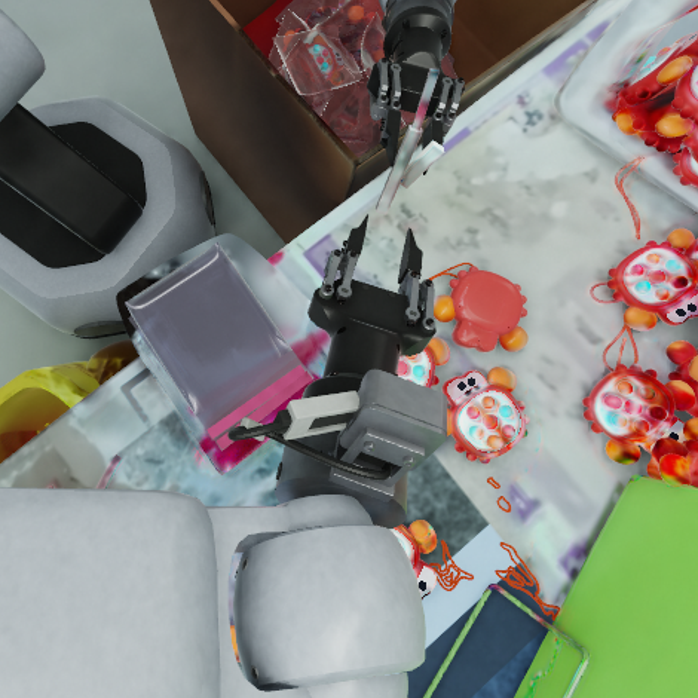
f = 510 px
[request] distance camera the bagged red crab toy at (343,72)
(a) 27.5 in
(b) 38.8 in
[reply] (b)
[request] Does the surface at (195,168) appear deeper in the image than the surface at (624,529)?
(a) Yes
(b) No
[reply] (a)
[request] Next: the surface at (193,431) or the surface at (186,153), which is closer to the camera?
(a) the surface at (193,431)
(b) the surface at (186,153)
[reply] (a)
